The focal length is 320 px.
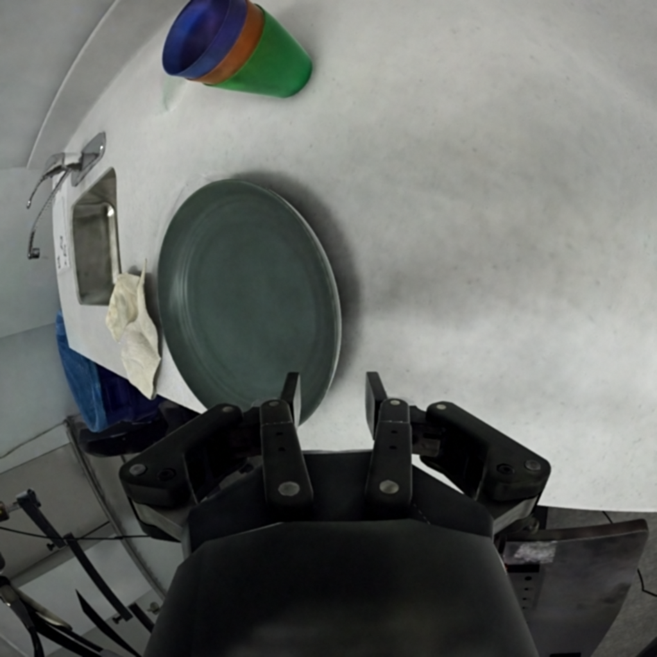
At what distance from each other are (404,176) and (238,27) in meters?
0.156

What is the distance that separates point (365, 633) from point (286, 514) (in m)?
0.049

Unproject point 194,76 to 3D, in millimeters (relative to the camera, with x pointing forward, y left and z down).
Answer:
(162, 93, -174)

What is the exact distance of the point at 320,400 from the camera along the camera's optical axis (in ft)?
0.822

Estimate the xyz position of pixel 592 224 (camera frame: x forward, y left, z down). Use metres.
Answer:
(0.150, -0.168, -0.066)

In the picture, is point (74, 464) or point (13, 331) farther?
point (74, 464)

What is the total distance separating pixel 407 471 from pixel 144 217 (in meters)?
0.479

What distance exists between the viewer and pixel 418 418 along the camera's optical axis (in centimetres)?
12.6

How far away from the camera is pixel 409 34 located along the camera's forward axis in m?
0.172

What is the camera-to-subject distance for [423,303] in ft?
0.745

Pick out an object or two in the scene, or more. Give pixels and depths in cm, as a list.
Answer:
- blue cup (213, 23): 16.4 cm
- faucet base plate (92, 151): 45.9 cm
- dark green plate (219, 264): 32.1 cm
- faucet handle (56, 167): 43.9 cm
- beige cloth (146, 364): 44.9 cm
- orange cup (215, 76): 16.6 cm

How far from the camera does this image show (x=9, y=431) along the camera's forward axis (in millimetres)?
967

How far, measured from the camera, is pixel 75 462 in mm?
1269

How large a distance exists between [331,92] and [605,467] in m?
0.374

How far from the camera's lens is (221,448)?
123mm

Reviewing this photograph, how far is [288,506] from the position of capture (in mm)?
69

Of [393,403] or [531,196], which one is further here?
[531,196]

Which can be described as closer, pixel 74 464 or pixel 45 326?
pixel 45 326
